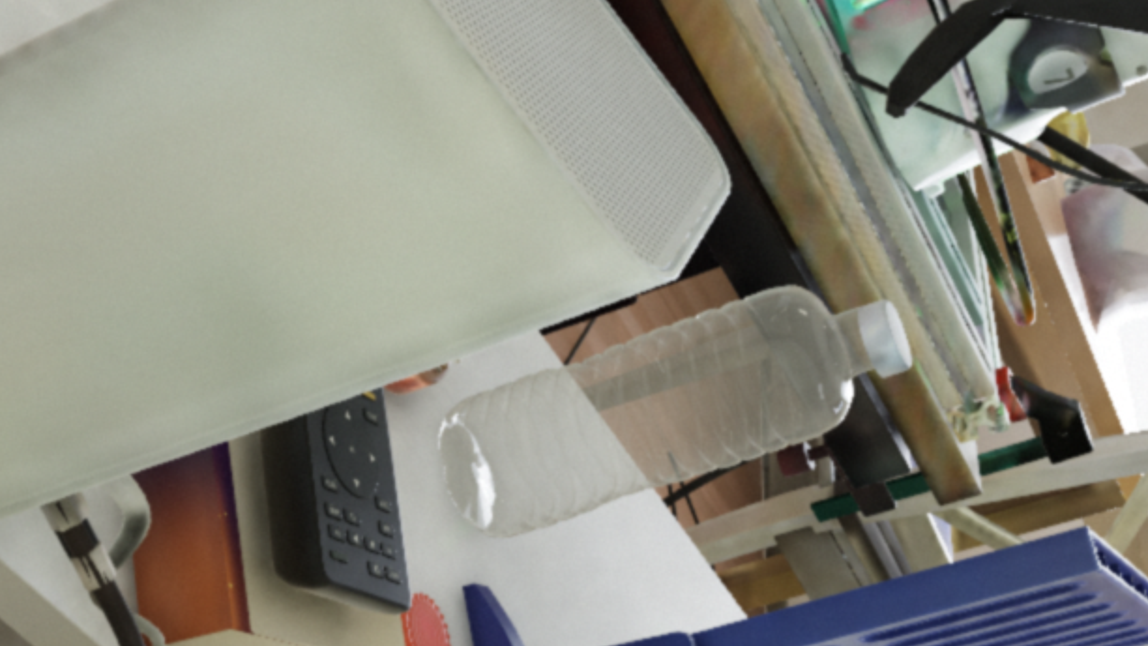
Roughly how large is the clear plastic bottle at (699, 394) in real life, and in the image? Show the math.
Actual span ≈ 18.1 cm
Endpoints: (445, 482), (862, 339)
Span in pixels = √((862 - 445)² + (482 - 339)²) = 441 px
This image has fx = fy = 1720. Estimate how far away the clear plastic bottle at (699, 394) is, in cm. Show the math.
Depth = focal length × actual span / span in pixels = 1720 × 18.1 / 441 = 70.6 cm
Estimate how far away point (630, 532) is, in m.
0.913
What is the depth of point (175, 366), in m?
0.393
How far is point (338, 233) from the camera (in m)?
0.370
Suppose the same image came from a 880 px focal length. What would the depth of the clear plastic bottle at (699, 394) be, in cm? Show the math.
Depth = focal length × actual span / span in pixels = 880 × 18.1 / 441 = 36.1 cm
